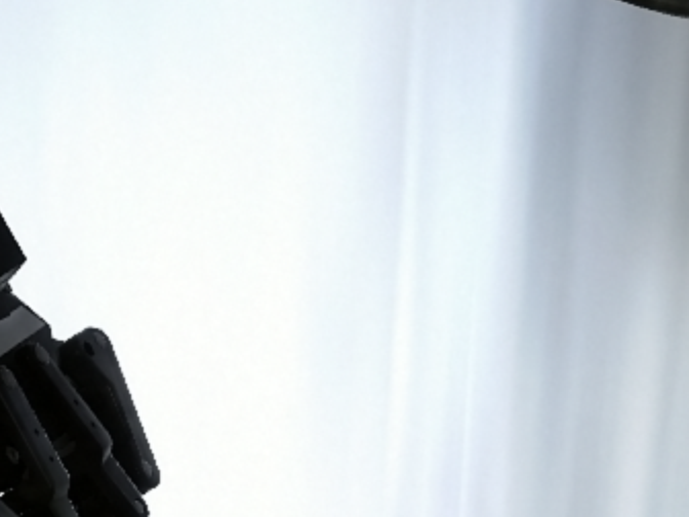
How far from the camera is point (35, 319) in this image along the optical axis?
2.411 ft

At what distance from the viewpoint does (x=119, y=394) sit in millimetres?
757

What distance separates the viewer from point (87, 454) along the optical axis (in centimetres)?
72.2

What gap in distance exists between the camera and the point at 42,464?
689 mm
